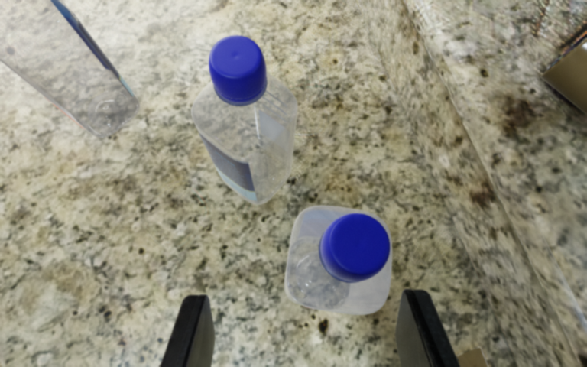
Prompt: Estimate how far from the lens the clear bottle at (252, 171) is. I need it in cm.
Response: 24.3 centimeters.

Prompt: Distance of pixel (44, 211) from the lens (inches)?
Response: 12.9 inches.

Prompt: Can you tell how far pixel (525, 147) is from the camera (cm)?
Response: 24.4 centimeters.

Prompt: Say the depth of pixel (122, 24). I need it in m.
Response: 0.399 meters.

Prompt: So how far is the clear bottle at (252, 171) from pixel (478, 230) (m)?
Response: 0.214 meters.

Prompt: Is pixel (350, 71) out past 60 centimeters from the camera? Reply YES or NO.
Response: NO.

